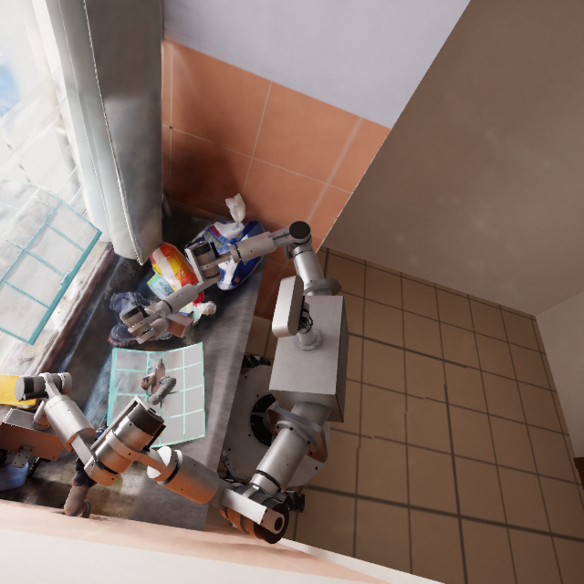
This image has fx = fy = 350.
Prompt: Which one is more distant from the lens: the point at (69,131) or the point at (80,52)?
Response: the point at (69,131)

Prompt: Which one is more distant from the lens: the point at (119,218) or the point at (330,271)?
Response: the point at (330,271)

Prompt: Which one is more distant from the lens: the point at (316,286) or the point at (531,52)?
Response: the point at (531,52)

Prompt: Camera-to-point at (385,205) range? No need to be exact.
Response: 238 centimeters

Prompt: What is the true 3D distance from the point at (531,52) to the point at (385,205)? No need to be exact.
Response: 105 centimeters

